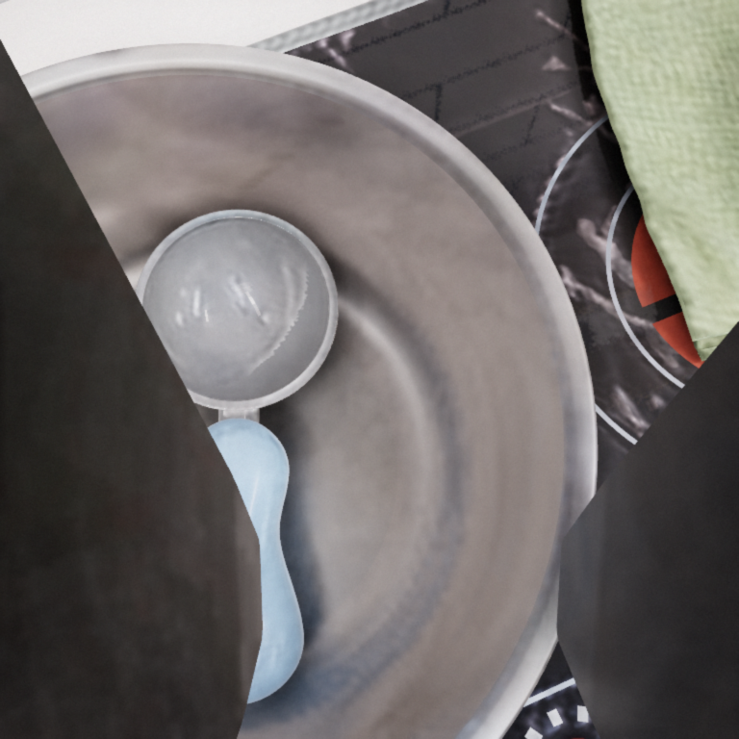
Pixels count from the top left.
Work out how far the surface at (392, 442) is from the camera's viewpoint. That's 15.4cm.
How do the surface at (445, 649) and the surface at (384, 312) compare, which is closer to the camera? The surface at (445, 649), by the look of it.
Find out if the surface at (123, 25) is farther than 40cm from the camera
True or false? False.
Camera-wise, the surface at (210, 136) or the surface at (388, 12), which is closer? That would be the surface at (210, 136).
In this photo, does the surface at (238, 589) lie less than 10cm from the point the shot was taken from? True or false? True.
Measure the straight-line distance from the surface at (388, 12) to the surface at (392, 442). ~9.7cm
